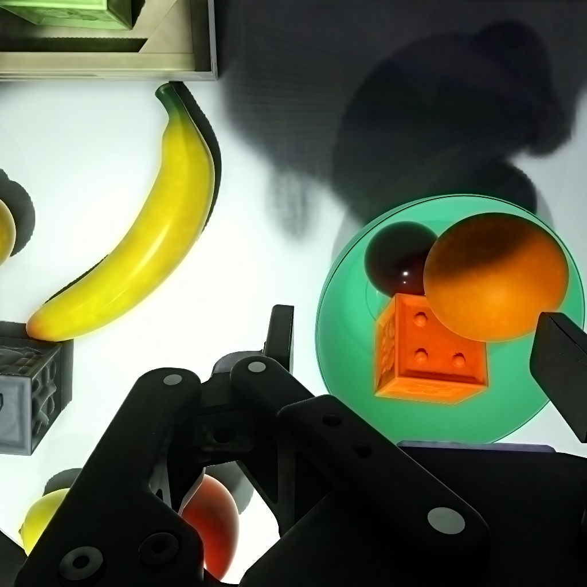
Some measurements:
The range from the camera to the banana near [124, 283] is 12.3 inches.
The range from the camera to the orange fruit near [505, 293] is 9.6 inches.
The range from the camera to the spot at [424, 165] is 13.4 inches.
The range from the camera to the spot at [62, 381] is 14.4 inches.
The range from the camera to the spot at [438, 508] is 2.9 inches.
